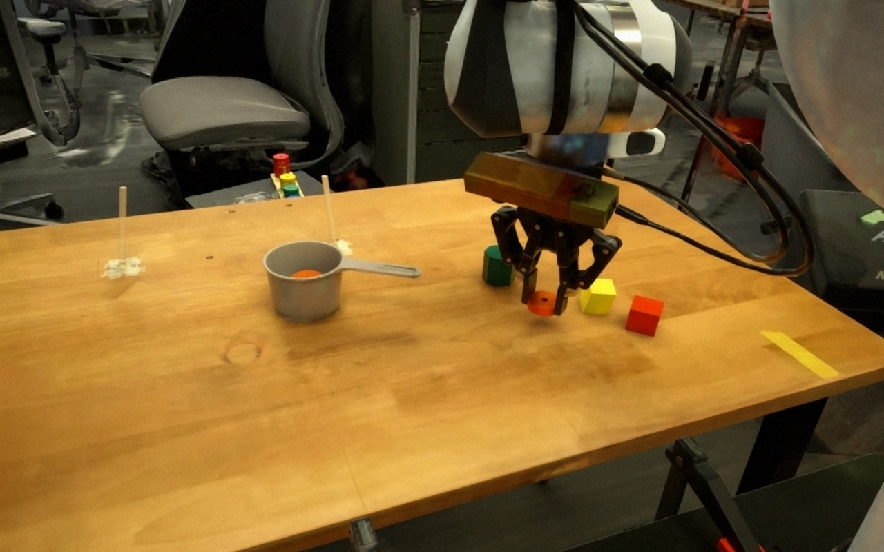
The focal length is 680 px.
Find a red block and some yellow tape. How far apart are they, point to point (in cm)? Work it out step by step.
Red block: at (646, 325), depth ≈ 73.2 cm
Yellow tape: at (804, 357), depth ≈ 71.5 cm
Difference across the image ≈ 16.5 cm
Depth difference = 73.2 - 71.5 = 1.7 cm
Distance = √(difference across the image² + depth difference²) = √(16.5² + 1.7²) = 16.6 cm
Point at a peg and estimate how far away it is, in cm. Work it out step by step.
Pixel: (122, 217)
Opposite edges: (121, 266), (123, 186)
Size in the image = √((123 - 121)² + (266 - 186)²) = 80 px
True size ≈ 9.8 cm
Distance = focal length · true size / size in the image = 680 · 9.8 / 80 = 83.3 cm
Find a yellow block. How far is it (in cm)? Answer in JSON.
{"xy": [602, 291], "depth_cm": 76.1}
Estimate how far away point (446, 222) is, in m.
0.962
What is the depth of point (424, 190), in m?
1.057
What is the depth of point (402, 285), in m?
0.810
